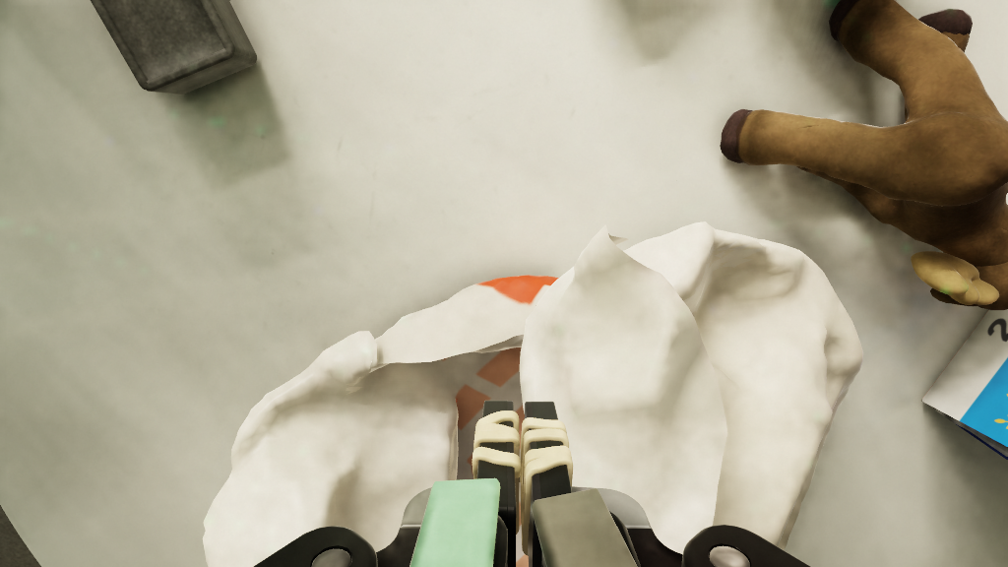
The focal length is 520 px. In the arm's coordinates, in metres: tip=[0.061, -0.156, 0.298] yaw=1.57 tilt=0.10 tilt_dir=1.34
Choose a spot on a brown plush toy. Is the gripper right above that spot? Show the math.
Brown plush toy: pixel (960, 126)
Where the gripper would land: (476, 247)
Gap right in the picture ≈ 0.216 m
Gap up in the picture ≈ 0.070 m
Picture right, in the arm's axes = (cos(yaw), sin(yaw)) = (cos(1.57), sin(1.57)) = (0.001, 1.000)
Picture up, in the arm's axes = (-sin(yaw), cos(yaw)) = (-1.000, 0.001)
Move = gap right * picture right + gap up * picture up = 0.216 * (0.001, 1.000) + 0.070 * (-1.000, 0.001) = (-0.070, 0.216) m
Goal = tip + move = (0.061, -0.156) + (-0.070, 0.216) = (-0.009, 0.060) m
Length of the move = sqrt((-0.070)^2 + 0.216^2) = 0.227 m
Lined up (within 0.02 m)? 0.227 >= 0.02, so no
